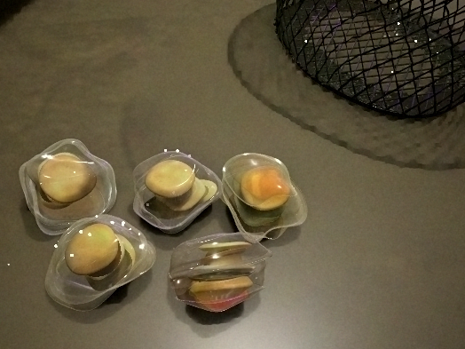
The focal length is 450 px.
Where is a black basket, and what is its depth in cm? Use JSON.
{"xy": [423, 104], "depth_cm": 29.7}
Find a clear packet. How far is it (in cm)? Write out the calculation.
Pixel: (275, 203)
Opposite edges: (238, 154), (282, 233)
Span in the image = √((282 - 238)² + (233 - 154)²) = 90 px
Actual span ≈ 4.5 cm
Distance from the camera = focal length × actual span / span in the image = 450 × 4.5 / 90 = 22.5 cm
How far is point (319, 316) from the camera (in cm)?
20.4
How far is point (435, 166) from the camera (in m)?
0.265
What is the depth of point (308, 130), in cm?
28.4
